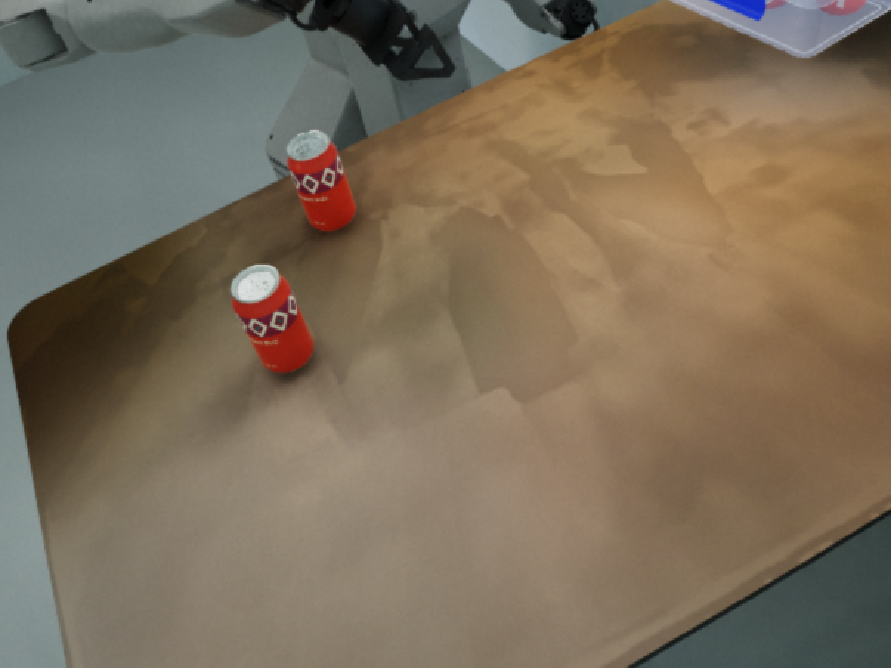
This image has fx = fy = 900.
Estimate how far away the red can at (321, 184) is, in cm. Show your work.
True size ≈ 12.9 cm
Edge pixels: (302, 133), (338, 228)
Apparent size = √((338 − 302)² + (228 − 133)²) = 102 px
Depth = focal length × true size ÷ apparent size = 900 × 12.9 ÷ 102 = 113.8 cm
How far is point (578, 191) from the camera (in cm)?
111.6
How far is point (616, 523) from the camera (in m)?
0.81
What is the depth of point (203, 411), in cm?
101.1
